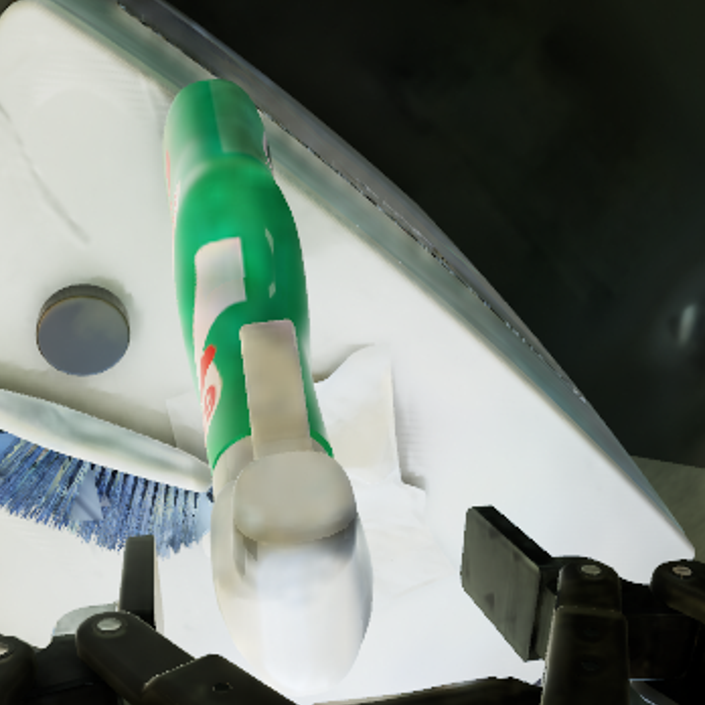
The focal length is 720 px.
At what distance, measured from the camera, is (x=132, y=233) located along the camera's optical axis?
0.350 meters

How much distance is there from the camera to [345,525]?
11.8cm

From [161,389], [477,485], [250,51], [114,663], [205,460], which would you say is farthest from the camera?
[250,51]

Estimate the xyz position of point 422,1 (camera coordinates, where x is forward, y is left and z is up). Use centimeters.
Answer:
(122.3, -14.4, 64.7)

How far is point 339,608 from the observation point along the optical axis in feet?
0.440

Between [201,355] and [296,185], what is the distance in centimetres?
16.6

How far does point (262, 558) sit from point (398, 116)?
1.313 meters

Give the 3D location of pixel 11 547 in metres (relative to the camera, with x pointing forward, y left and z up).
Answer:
(0.437, 0.231, -0.131)

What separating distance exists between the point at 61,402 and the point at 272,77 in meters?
0.989

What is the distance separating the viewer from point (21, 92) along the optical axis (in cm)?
29.6

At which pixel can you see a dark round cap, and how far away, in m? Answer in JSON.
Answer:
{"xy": [75, 321], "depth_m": 0.353}

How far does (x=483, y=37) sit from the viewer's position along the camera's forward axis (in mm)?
1289

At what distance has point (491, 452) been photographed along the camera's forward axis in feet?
1.648

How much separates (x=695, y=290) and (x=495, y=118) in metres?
0.788

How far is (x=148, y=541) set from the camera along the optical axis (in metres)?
0.142

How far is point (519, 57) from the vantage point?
1.329m

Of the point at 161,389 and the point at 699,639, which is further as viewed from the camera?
the point at 161,389

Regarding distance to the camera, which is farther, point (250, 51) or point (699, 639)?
point (250, 51)
